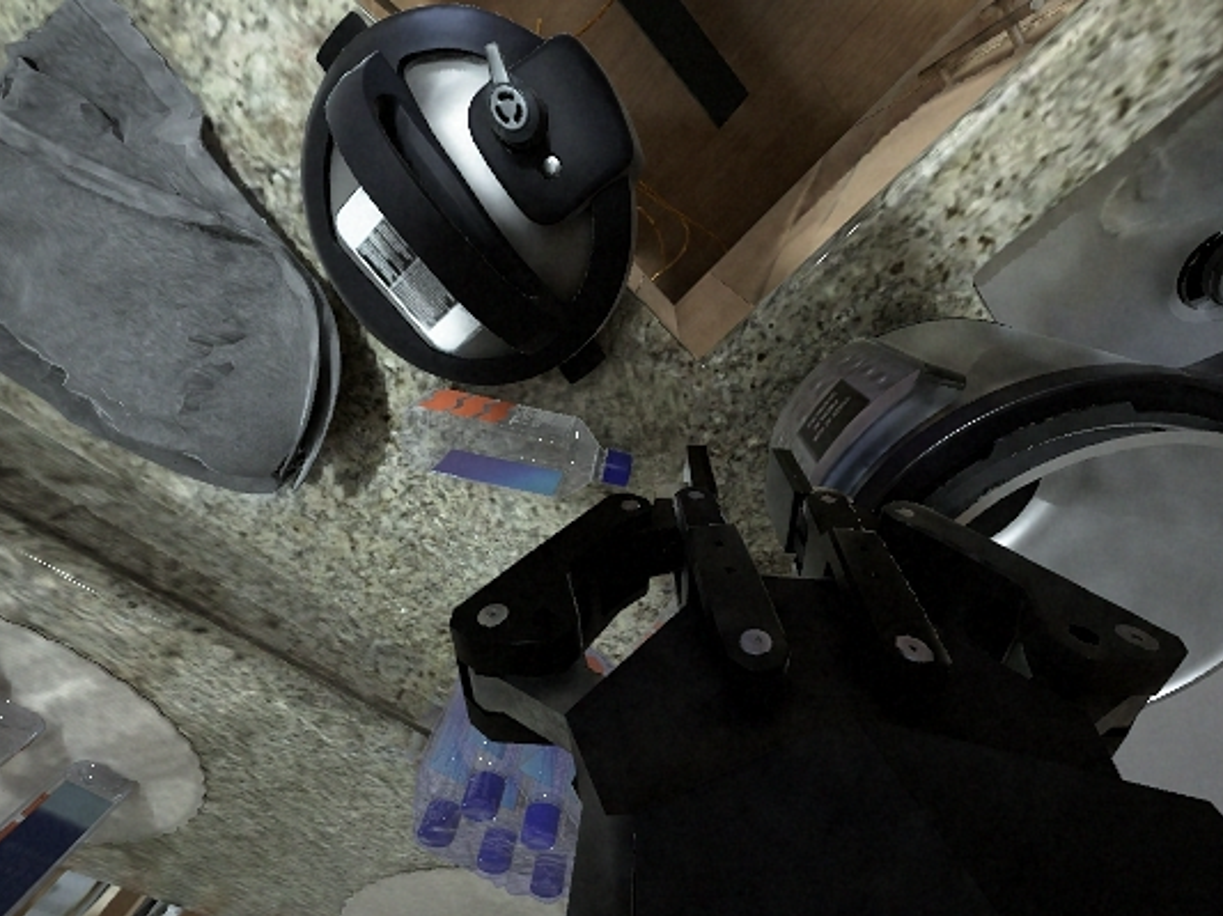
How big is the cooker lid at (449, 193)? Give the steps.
Real size ≈ 21.8 cm
Edges: (300, 178), (637, 212)
Size in pixels = sqrt((637 - 300)^2 + (212 - 178)^2) = 339 px
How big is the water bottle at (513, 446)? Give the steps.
Real size ≈ 16.2 cm
Edges: (401, 424), (605, 464)
Size in pixels = sqrt((605 - 401)^2 + (464 - 424)^2) = 208 px
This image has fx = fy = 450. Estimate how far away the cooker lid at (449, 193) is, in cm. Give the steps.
Depth = focal length * real size / size in pixels = 450 * 21.8 / 339 = 28.9 cm
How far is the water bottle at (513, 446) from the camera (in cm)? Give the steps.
Depth = focal length * real size / size in pixels = 450 * 16.2 / 208 = 35.0 cm
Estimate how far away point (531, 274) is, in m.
0.306
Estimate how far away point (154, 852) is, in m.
0.536
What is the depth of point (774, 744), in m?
0.065
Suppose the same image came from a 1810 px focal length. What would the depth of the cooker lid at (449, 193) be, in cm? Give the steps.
Depth = focal length * real size / size in pixels = 1810 * 21.8 / 339 = 116.4 cm
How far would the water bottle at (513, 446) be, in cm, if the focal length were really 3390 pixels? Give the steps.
Depth = focal length * real size / size in pixels = 3390 * 16.2 / 208 = 264.0 cm
